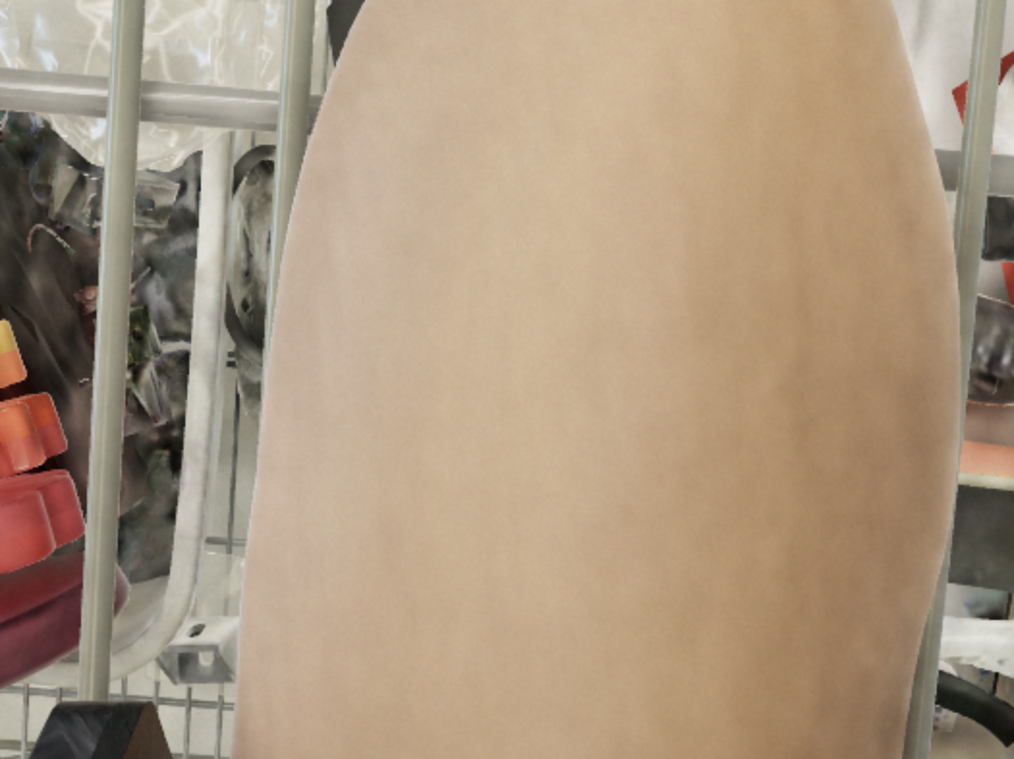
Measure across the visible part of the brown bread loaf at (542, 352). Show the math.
Actual size ≈ 5.7 cm
Edge pixels: (272, 334), (959, 381)
Size in pixels = √((959 − 272)² + (381 − 334)²) = 689 px
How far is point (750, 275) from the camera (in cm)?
8.8
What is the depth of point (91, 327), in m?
0.688
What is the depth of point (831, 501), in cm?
9.3
